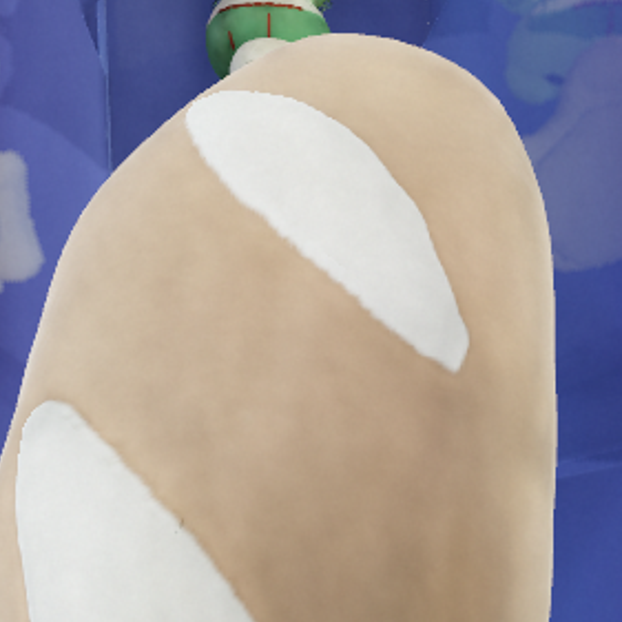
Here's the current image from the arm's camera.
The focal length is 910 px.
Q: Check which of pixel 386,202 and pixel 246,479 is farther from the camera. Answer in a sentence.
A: Pixel 386,202 is the more distant one.
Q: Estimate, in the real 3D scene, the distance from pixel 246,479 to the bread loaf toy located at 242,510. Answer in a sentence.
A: That's roughly 3 mm.
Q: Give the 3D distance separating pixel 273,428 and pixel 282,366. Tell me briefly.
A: Approximately 6 mm.
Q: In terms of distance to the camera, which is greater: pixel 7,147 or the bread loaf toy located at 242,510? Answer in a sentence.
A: Pixel 7,147 is further.
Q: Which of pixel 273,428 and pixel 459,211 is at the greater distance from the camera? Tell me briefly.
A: Pixel 459,211, I'd say.
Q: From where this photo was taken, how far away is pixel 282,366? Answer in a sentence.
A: It's roughly 82 mm from the lens.
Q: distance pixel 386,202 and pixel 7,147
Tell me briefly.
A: About 100 mm apart.
